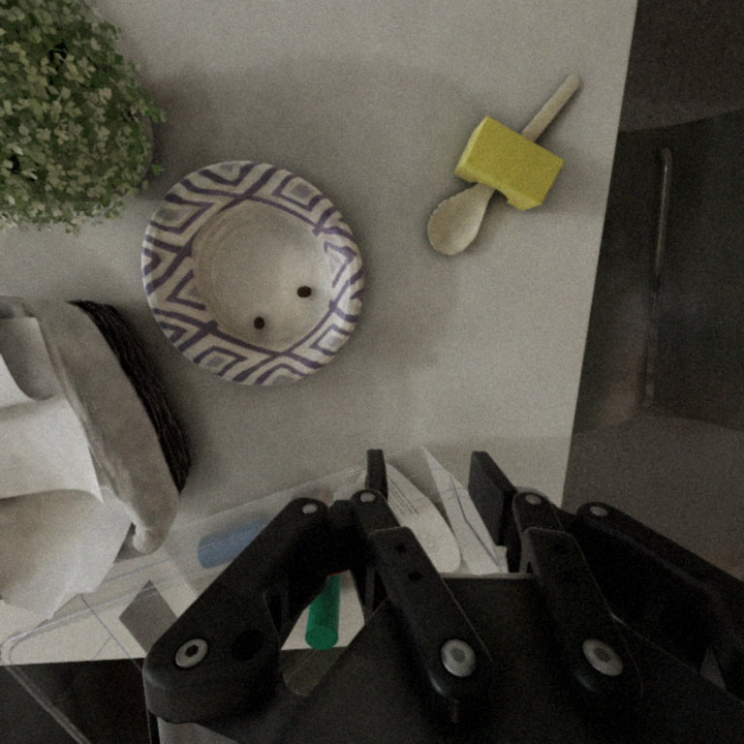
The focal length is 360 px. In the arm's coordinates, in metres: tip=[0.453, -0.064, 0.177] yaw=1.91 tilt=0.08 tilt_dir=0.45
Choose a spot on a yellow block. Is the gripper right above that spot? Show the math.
Yellow block: pixel (485, 151)
Going straight down, the gripper lands at: (394, 374)
Gap right in the image ≈ 0.049 m
Gap up in the image ≈ 0.162 m
Image right, in the arm's axes = (cos(yaw), sin(yaw)) = (cos(1.91), sin(1.91)) = (-0.333, 0.943)
Image up, in the arm's axes = (-sin(yaw), cos(yaw)) = (-0.943, -0.333)
Move = gap right × image right + gap up × image up = 0.049 × (-0.333, 0.943) + 0.162 × (-0.943, -0.333) = (-0.169, -0.008) m
Target = tip + move = (0.453, -0.064) + (-0.169, -0.008) = (0.284, -0.072) m
Length of the move = √((-0.169)² + (-0.008)²) = 0.169 m
Lined up (within 0.02 m)? 0.169 ≥ 0.02, so no
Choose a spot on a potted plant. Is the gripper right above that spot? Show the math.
Potted plant: pixel (69, 120)
Going straight down, the gripper lands at: (394, 374)
Gap right in the image ≈ -0.163 m
Gap up in the image ≈ 0.146 m
Image right, in the arm's axes = (cos(yaw), sin(yaw)) = (cos(1.91), sin(1.91)) = (-0.333, 0.943)
Image up, in the arm's axes = (-sin(yaw), cos(yaw)) = (-0.943, -0.333)
Move = gap right × image right + gap up × image up = -0.163 × (-0.333, 0.943) + 0.146 × (-0.943, -0.333) = (-0.083, -0.202) m
Target = tip + move = (0.453, -0.064) + (-0.083, -0.202) = (0.370, -0.266) m
Length of the move = √((-0.083)² + (-0.202)²) = 0.218 m
Lined up (within 0.02 m)? 0.218 ≥ 0.02, so no
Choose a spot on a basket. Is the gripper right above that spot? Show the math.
Basket: pixel (108, 404)
Going straight down, the gripper lands at: (394, 374)
Gap right in the image ≈ -0.189 m
Gap up in the image ≈ -0.001 m
Image right, in the arm's axes = (cos(yaw), sin(yaw)) = (cos(1.91), sin(1.91)) = (-0.333, 0.943)
Image up, in the arm's axes = (-sin(yaw), cos(yaw)) = (-0.943, -0.333)
Move = gap right × image right + gap up × image up = -0.189 × (-0.333, 0.943) + (-0.001) × (-0.943, -0.333) = (0.064, -0.178) m
Target = tip + move = (0.453, -0.064) + (0.064, -0.178) = (0.517, -0.242) m
Length of the move = √(0.064² + (-0.178)²) = 0.189 m
Lined up (within 0.02 m)? 0.189 ≥ 0.02, so no
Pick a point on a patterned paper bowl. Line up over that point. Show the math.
Patterned paper bowl: pixel (254, 246)
Going straight down, the gripper lands at: (394, 374)
Gap right in the image ≈ -0.112 m
Gap up in the image ≈ 0.100 m
Image right, in the arm's axes = (cos(yaw), sin(yaw)) = (cos(1.91), sin(1.91)) = (-0.333, 0.943)
Image up, in the arm's axes = (-sin(yaw), cos(yaw)) = (-0.943, -0.333)
Move = gap right × image right + gap up × image up = -0.112 × (-0.333, 0.943) + 0.100 × (-0.943, -0.333) = (-0.057, -0.139) m
Target = tip + move = (0.453, -0.064) + (-0.057, -0.139) = (0.396, -0.203) m
Length of the move = √((-0.057)² + (-0.139)²) = 0.150 m
Lined up before the move (within 0.02 m)? 0.150 ≥ 0.02, so no
